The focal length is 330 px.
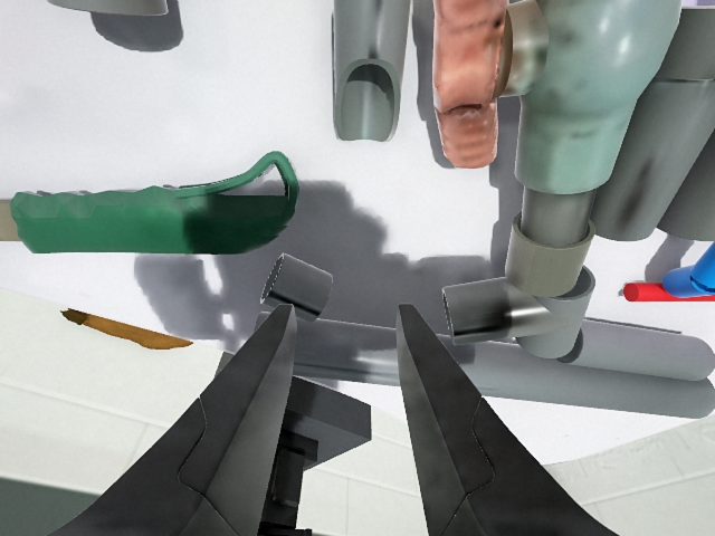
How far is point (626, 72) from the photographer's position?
3.47 inches

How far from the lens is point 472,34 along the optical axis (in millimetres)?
95

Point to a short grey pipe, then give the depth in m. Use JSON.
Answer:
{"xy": [664, 353], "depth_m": 0.197}

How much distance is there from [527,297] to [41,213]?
8.97 inches

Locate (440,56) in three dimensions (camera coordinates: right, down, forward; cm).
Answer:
(2.5, -6.5, 10.1)

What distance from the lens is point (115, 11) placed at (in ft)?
0.294

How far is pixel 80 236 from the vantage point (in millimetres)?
151

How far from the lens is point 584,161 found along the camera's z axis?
10.8cm

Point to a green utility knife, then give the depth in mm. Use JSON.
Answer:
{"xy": [172, 210], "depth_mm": 141}

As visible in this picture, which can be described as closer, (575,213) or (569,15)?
(569,15)

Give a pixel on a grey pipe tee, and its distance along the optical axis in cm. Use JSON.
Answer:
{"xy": [507, 306], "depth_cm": 16.6}

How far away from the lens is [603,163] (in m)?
0.109

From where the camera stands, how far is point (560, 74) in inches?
3.66

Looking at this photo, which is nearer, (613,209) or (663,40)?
(663,40)

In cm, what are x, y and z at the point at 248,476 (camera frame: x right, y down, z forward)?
(-2.2, 4.2, 6.7)

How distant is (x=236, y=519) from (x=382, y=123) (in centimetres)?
12.9

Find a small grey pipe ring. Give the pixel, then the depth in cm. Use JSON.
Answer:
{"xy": [305, 287], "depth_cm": 16.4}

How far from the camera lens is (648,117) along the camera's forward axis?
0.364 ft

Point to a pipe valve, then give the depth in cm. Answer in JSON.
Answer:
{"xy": [619, 47], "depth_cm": 8.4}

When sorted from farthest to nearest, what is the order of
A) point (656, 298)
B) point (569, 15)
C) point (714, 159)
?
point (656, 298)
point (714, 159)
point (569, 15)

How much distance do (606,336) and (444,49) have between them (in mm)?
185

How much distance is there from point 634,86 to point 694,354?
0.195m
